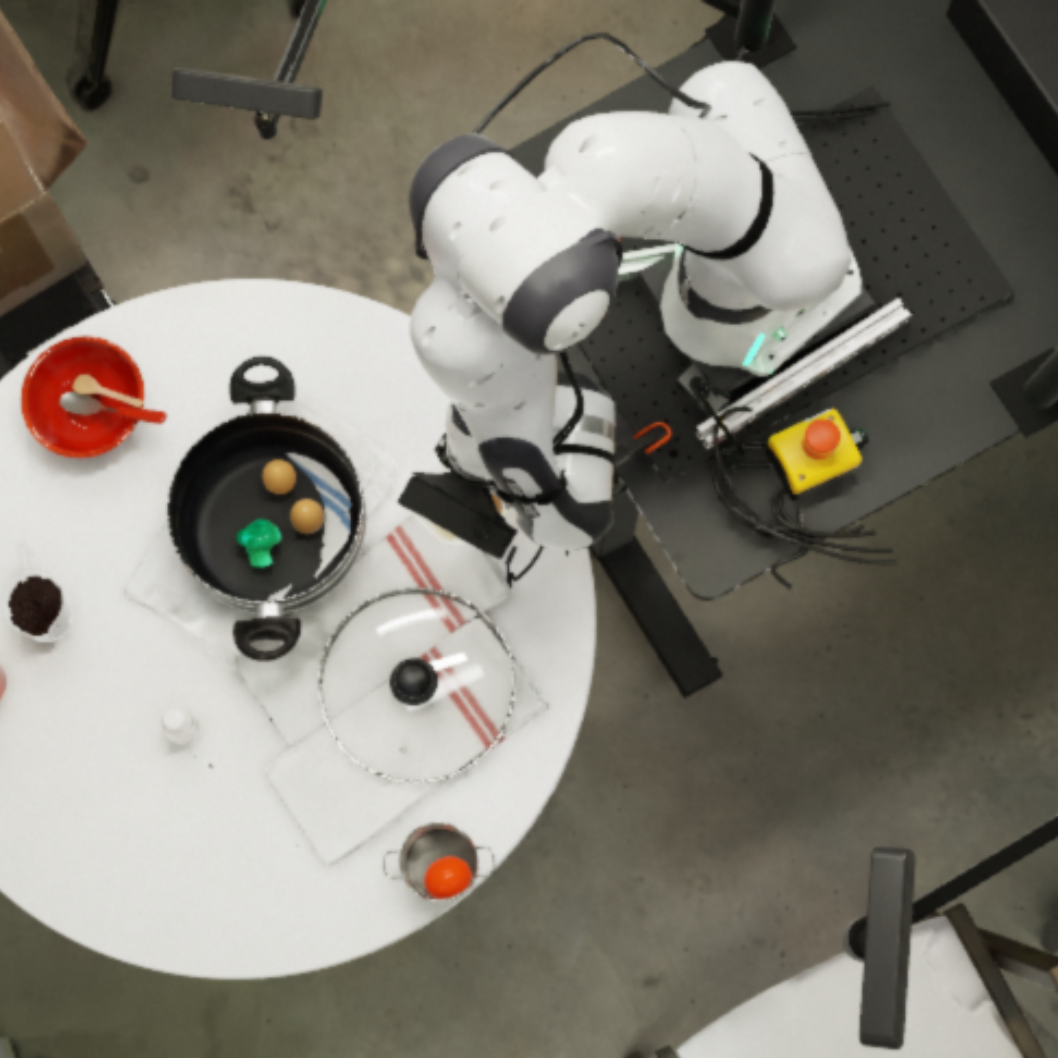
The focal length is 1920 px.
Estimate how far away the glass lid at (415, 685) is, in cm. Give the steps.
True size ≈ 24.3 cm
Edge pixels: (318, 685), (515, 685)
Size in pixels = 515 - 318 = 197 px
Distance from the camera = focal length · true size / size in pixels = 1920 · 24.3 / 197 = 236.8 cm
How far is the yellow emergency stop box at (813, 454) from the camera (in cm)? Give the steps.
True size ≈ 10.7 cm
Edge pixels: (776, 472), (864, 430)
Size in pixels = √((864 - 776)² + (472 - 430)²) = 98 px
Distance from the camera = focal length · true size / size in pixels = 1920 · 10.7 / 98 = 209.6 cm
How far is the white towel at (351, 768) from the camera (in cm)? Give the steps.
True size ≈ 14.7 cm
Edge pixels: (320, 727), (392, 822)
Size in pixels = √((392 - 320)² + (822 - 727)²) = 119 px
Distance from the camera = focal length · true size / size in pixels = 1920 · 14.7 / 119 = 237.2 cm
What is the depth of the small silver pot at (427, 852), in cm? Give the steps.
True size ≈ 9.5 cm
Edge pixels: (419, 896), (459, 829)
Size in pixels = √((459 - 419)² + (896 - 829)²) = 78 px
Distance from the camera = focal length · true size / size in pixels = 1920 · 9.5 / 78 = 233.8 cm
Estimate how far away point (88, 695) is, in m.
2.435
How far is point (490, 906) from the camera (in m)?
3.011
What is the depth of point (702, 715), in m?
3.027
